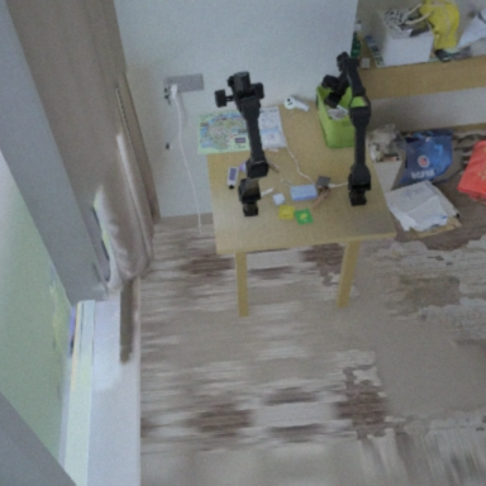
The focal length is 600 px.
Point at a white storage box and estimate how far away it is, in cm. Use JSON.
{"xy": [403, 43], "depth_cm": 296.7}
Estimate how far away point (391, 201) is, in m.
3.467
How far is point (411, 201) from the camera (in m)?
3.449
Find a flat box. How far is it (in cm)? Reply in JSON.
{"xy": [452, 222], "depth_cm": 338.0}
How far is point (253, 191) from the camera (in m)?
2.485
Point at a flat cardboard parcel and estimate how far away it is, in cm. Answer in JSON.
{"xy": [419, 205], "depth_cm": 342.4}
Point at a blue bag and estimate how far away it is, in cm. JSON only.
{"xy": [427, 157], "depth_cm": 348.0}
